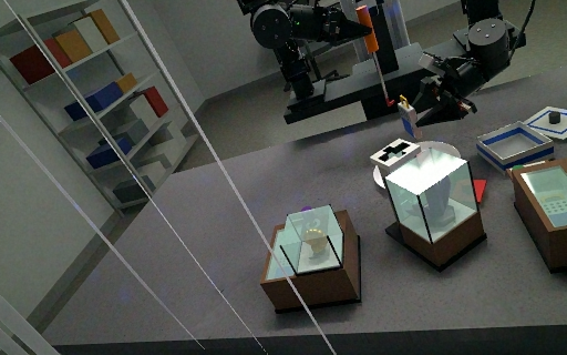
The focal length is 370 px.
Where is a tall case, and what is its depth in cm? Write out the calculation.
Location: (433, 215)
Edge pixels: (415, 144), (444, 269)
Size in pixels = sqrt((444 - 415)^2 + (269 - 144)^2) = 128 px
Physical size: about 20.8 cm
Depth = focal length * physical size / size in pixels = 370 * 20.8 / 128 = 60.1 cm
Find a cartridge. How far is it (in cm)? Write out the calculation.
Location: (411, 120)
Edge pixels: (403, 96), (415, 139)
Size in pixels = sqrt((415 - 403)^2 + (139 - 96)^2) = 45 px
Physical size: about 9.4 cm
Depth = focal length * physical size / size in pixels = 370 * 9.4 / 45 = 77.3 cm
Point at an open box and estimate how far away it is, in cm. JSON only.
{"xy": [498, 152], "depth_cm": 78.5}
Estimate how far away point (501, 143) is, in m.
0.806
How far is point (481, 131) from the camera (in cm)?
87.9
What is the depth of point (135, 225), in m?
1.233
